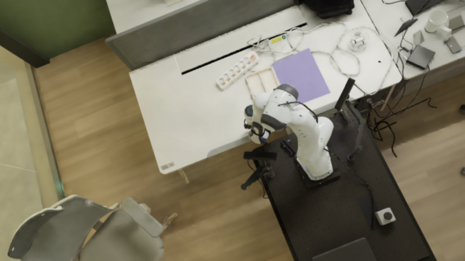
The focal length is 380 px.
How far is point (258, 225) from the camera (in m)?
2.906
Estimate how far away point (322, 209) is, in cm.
214.7
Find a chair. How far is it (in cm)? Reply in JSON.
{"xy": [127, 235], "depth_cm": 257.5}
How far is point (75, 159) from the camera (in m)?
3.246
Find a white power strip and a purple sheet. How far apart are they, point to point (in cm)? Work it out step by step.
White power strip: pixel (230, 77), depth ≈ 241.8 cm
Purple sheet: pixel (307, 88), depth ≈ 237.0 cm
Offset in the image plane ≈ 48.4 cm
Depth offset = 241.8 - 237.0 = 4.8 cm
Straight-line distance = sqrt(offset in the image plane^2 + depth offset^2) = sqrt(48.4^2 + 4.8^2) = 48.6 cm
